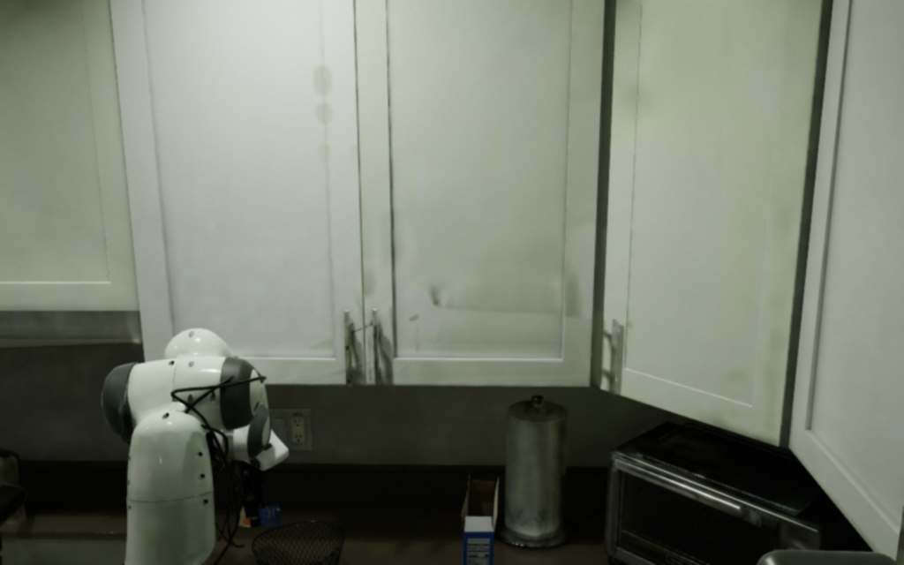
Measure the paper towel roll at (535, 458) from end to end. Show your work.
Real size ≈ 29.9 cm
Endpoints: (532, 540), (537, 414)
Size in the image = √((537 − 532)² + (540 − 414)²) = 126 px
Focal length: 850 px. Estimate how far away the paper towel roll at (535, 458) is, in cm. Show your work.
Distance = focal length × real size ÷ size in the image = 850 × 29.9 ÷ 126 = 201.7 cm
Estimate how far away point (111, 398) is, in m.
1.163
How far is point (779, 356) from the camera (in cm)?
140.7
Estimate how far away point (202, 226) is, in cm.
166.5
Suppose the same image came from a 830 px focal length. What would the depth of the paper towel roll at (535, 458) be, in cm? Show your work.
Distance = focal length × real size ÷ size in the image = 830 × 29.9 ÷ 126 = 197.0 cm
